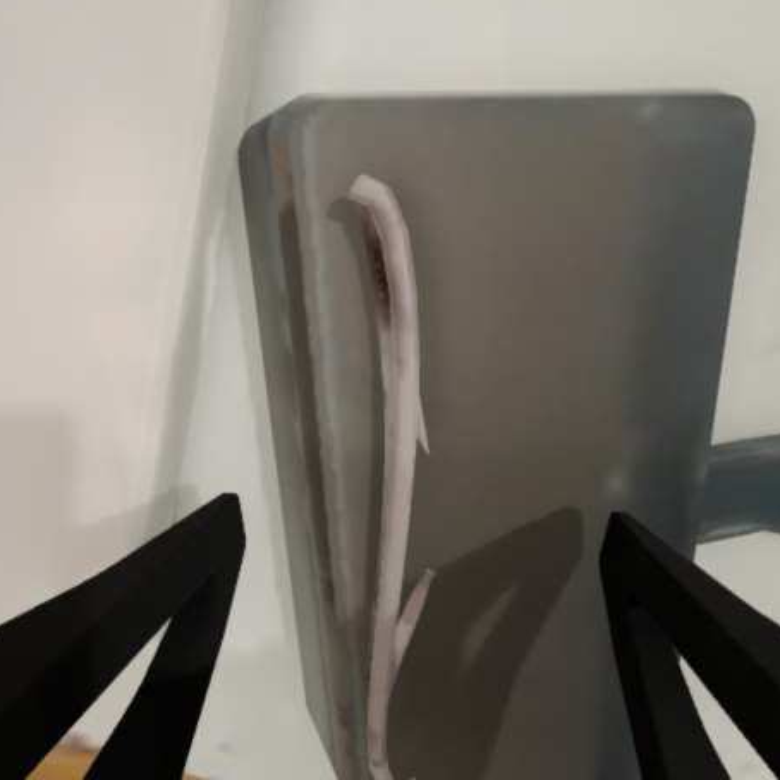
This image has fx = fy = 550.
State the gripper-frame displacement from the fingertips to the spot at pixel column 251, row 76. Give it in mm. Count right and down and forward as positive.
[-38, -77, 50]
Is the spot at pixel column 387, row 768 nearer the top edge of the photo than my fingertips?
no
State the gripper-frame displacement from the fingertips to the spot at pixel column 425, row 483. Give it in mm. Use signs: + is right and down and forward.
[1, -6, 6]
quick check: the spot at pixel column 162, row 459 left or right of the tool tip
left
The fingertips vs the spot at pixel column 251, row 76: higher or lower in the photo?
lower
